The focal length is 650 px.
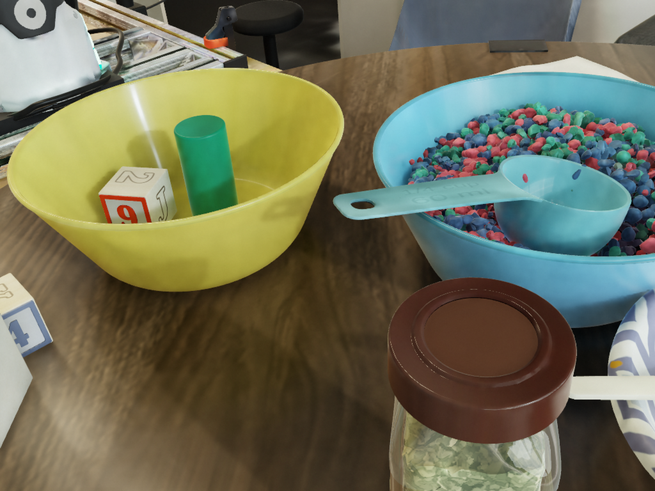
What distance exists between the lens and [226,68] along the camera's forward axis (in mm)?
415

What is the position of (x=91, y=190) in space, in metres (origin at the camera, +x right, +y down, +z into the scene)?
(-0.141, -0.033, 0.388)

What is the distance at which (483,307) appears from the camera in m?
0.164

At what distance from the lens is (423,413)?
14.9 centimetres

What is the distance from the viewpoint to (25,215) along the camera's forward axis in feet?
1.370

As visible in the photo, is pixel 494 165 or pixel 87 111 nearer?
pixel 494 165

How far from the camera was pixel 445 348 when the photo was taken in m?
0.154

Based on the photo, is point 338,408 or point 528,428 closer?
point 528,428

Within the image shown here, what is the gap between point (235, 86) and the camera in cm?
41.5

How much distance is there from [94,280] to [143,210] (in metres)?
0.047

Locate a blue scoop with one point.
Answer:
(547, 205)

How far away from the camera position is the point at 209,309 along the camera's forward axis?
332 mm

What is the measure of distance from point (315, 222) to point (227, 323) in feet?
0.305

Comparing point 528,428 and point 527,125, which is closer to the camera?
point 528,428

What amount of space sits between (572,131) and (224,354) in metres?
0.213

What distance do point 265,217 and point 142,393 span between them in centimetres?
9.7

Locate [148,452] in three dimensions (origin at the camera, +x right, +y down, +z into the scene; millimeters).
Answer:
(-73, 84, 265)

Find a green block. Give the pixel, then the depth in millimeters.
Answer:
[206,130], 350 millimeters

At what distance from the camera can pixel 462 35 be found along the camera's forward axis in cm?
200.0
